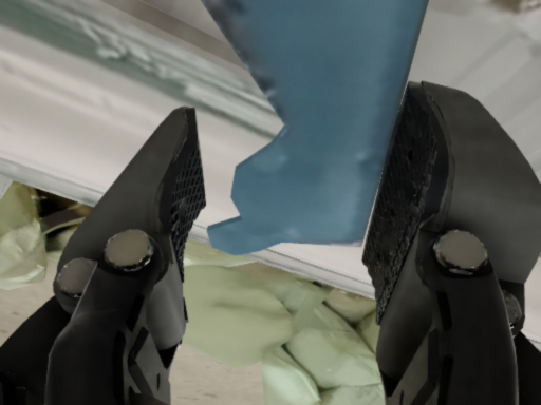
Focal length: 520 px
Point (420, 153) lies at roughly 94 millimetres from the camera.
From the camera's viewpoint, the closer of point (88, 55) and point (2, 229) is point (88, 55).
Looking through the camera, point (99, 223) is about 98 millimetres away.
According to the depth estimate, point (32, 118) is 215 millimetres from the camera.
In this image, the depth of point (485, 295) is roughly 72 millimetres.
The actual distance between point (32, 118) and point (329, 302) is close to 1721 millimetres.
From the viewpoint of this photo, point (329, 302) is 1861 millimetres away.
